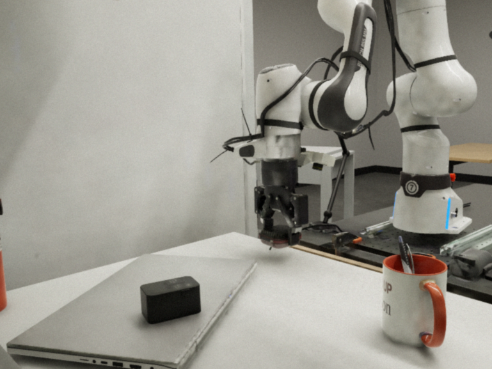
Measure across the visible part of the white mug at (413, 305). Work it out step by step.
Physical size ≈ 12.6 cm
Edge pixels: (413, 346), (415, 254)
Apparent size = √((415 - 413)² + (346 - 254)²) = 92 px
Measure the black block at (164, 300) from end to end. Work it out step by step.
Physical size ≈ 8.1 cm
Edge pixels: (141, 305), (200, 293)
Apparent size = √((200 - 141)² + (305 - 293)²) = 60 px
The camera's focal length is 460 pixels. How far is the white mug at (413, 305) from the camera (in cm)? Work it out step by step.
Distance = focal length · physical size / apparent size = 460 · 12.6 / 92 = 63.0 cm
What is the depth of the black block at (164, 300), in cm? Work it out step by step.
Distance = focal length · physical size / apparent size = 460 · 8.1 / 60 = 62.1 cm
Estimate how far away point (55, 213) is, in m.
0.90
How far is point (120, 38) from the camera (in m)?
0.96
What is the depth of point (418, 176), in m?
1.11
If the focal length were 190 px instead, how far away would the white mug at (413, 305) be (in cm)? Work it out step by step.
Distance = focal length · physical size / apparent size = 190 · 12.6 / 92 = 26.0 cm
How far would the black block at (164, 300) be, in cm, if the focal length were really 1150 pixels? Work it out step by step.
Distance = focal length · physical size / apparent size = 1150 · 8.1 / 60 = 155.2 cm
